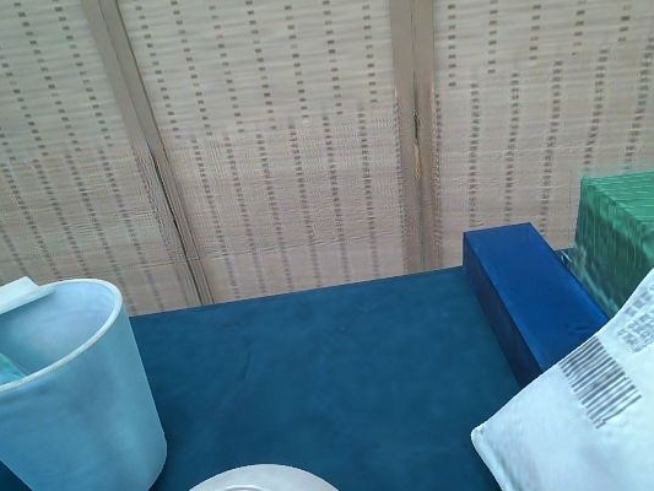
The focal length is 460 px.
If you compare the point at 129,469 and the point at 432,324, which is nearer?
the point at 129,469

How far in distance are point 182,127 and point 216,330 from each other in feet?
2.02

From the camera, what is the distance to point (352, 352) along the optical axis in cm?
32.1

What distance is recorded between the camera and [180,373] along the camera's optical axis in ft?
1.08

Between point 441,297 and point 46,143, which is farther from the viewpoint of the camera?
point 46,143

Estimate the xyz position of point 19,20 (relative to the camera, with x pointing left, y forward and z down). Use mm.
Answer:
(514, 807, -377)

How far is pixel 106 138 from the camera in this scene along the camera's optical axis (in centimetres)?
90.2

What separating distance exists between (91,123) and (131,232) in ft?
0.75

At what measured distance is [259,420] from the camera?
11.17 inches

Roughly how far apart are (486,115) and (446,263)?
301mm

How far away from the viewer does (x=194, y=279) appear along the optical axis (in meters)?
1.04

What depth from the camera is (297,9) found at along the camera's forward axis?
0.75 m

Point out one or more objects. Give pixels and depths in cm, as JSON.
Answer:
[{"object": "dark blue box", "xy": [523, 366], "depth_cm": 26.0}]

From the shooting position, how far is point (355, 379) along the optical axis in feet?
0.98

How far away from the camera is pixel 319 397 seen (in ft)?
0.96

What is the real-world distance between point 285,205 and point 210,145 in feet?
0.59

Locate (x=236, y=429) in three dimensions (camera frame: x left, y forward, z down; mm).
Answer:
(54, 281, 110)

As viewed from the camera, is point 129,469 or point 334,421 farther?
point 334,421
